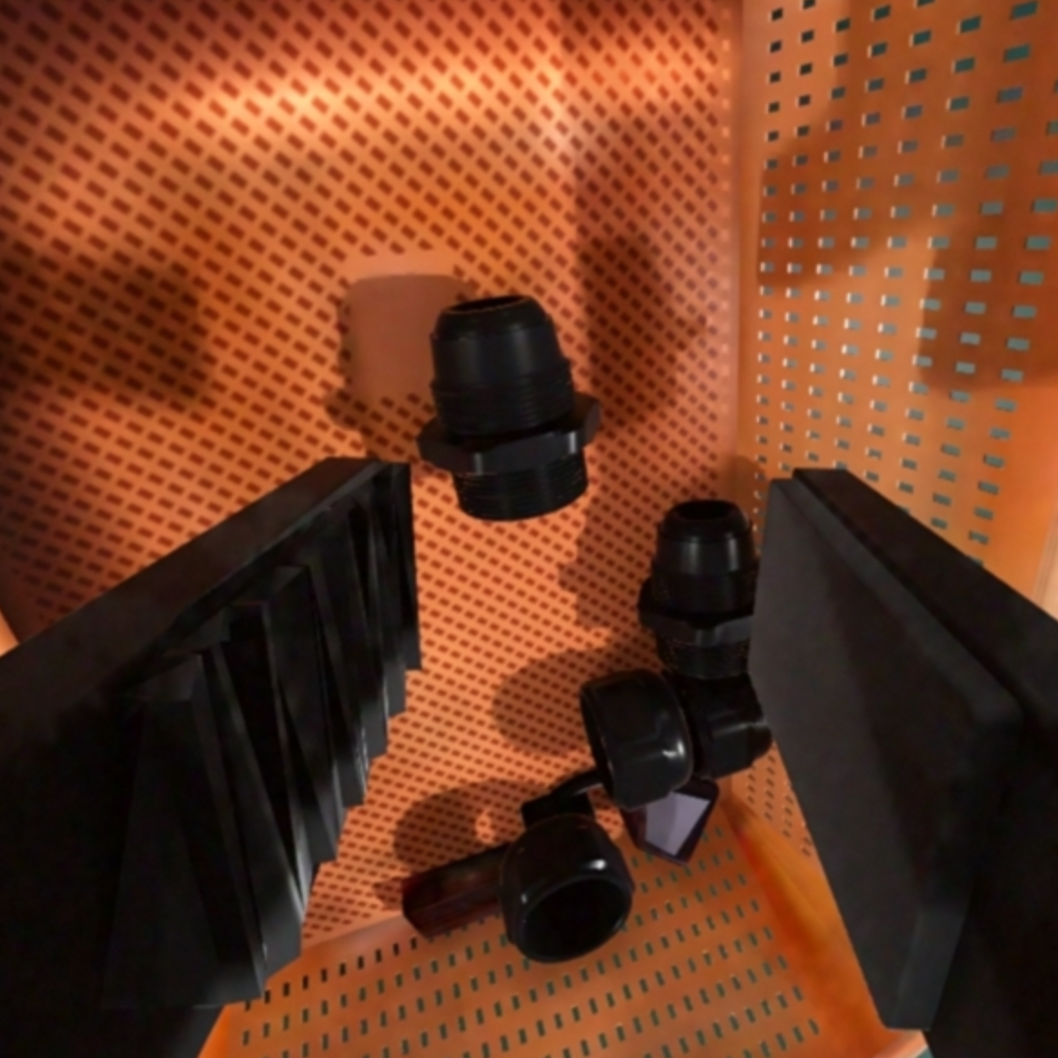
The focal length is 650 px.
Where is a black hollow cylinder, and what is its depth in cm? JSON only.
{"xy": [573, 904], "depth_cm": 22.1}
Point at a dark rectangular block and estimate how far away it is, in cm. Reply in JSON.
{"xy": [448, 908], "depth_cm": 22.0}
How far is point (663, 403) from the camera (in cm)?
18.7
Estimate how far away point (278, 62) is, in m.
0.130
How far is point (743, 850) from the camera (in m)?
0.251
